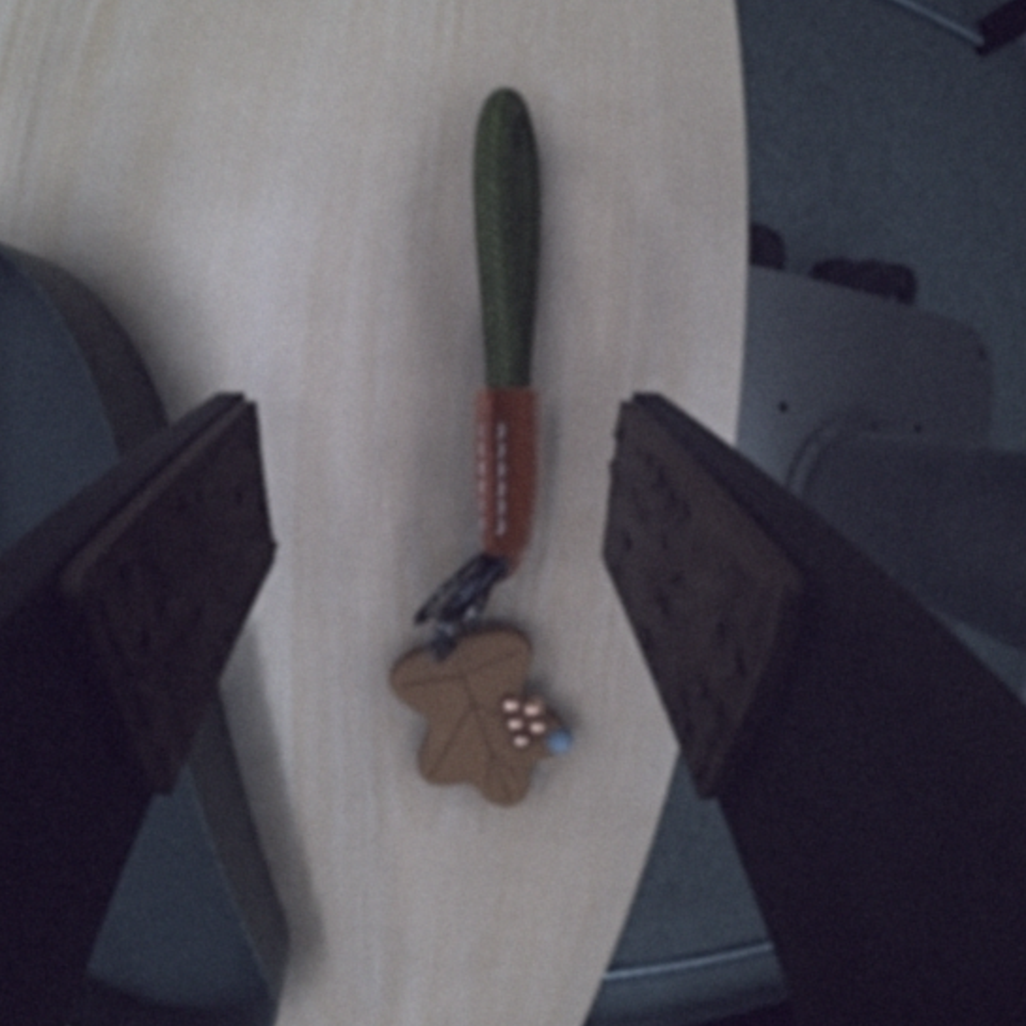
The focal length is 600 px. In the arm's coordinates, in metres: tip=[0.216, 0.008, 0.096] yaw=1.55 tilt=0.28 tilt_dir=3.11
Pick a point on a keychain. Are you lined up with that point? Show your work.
Keychain: pixel (437, 684)
Where the gripper would land: (442, 448)
Gap right in the image ~ -0.001 m
Gap up in the image ~ -0.056 m
Image right, in the arm's axes = (cos(yaw), sin(yaw)) = (cos(1.55), sin(1.55)) = (0.021, 1.000)
Image up, in the arm's axes = (-sin(yaw), cos(yaw)) = (-1.000, 0.021)
Move = gap right * image right + gap up * image up = -0.001 * (0.021, 1.000) + (-0.056) * (-1.000, 0.021) = (0.056, -0.002) m
Target = tip + move = (0.216, 0.008) + (0.056, -0.002) = (0.272, 0.006) m
Distance to move = sqrt(0.056**2 + (-0.002)**2) = 0.056 m
Lined up (within 0.02 m)? 0.056 >= 0.02, so no
